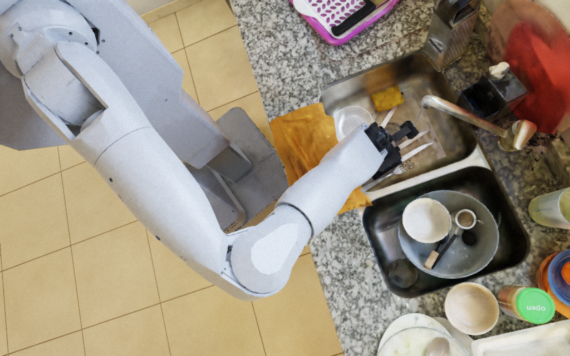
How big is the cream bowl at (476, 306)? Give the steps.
Physical span: about 10.6 cm
Edges: (472, 282), (472, 334)
Span in pixels = 334 - 282 = 52 px
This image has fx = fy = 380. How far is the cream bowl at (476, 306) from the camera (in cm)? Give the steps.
Distance from the camera = focal length * physical span / span in pixels = 380 * 10.6 / 52 = 77.5 cm
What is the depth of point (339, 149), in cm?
80.4
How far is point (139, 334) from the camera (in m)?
1.93
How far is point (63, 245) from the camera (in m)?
2.15
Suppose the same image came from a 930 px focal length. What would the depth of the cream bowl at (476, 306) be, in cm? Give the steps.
Distance from the camera = focal length * physical span / span in pixels = 930 * 10.6 / 52 = 189.6 cm
